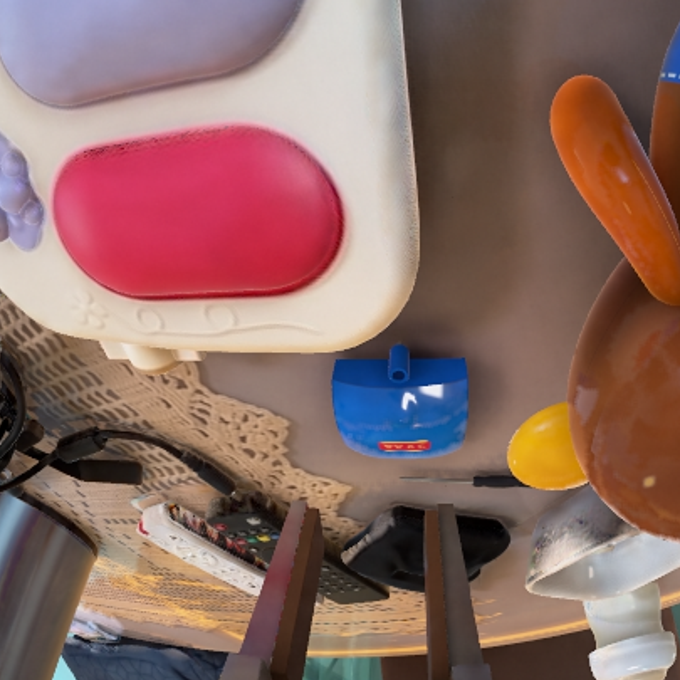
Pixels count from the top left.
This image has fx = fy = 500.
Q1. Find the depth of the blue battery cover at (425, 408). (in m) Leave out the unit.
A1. 0.175

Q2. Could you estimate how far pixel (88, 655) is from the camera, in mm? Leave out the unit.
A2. 674

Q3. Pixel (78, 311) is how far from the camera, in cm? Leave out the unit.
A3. 14.9

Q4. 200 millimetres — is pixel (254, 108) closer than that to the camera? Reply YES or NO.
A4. YES

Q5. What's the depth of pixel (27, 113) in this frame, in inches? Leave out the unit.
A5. 4.1

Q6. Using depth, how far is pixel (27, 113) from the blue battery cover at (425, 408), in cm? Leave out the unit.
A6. 15.6

